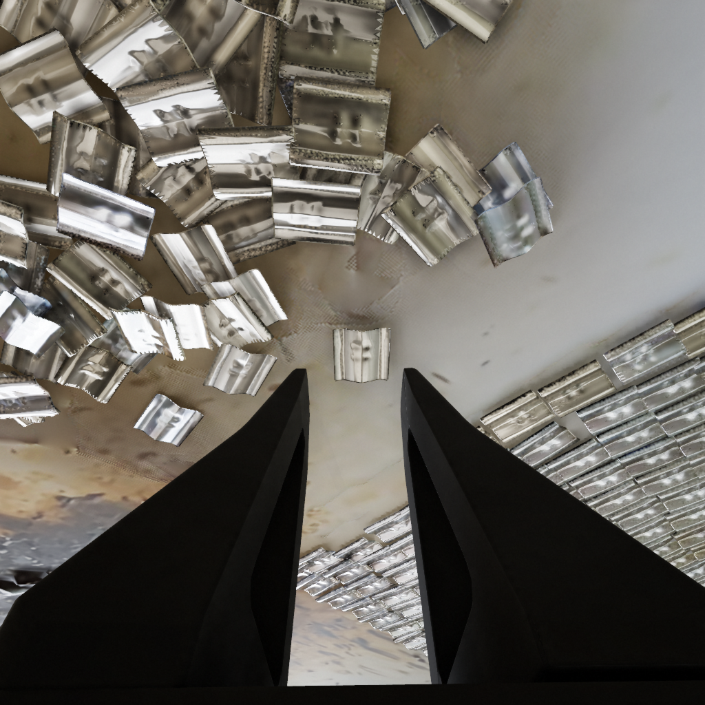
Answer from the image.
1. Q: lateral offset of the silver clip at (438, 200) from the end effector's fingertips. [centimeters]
1.7 centimeters right
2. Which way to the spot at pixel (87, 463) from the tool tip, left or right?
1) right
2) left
2) left
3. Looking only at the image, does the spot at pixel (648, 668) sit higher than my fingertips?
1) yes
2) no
2) no
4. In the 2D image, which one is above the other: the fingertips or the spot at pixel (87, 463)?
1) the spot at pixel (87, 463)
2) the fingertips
2) the fingertips
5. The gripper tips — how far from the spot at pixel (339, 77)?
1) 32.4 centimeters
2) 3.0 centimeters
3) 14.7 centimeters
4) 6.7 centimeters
4) 6.7 centimeters
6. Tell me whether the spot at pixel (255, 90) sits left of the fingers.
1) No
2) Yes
2) Yes
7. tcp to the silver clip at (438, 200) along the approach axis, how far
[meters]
0.006 meters
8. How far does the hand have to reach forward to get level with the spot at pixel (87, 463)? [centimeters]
1.4 centimeters
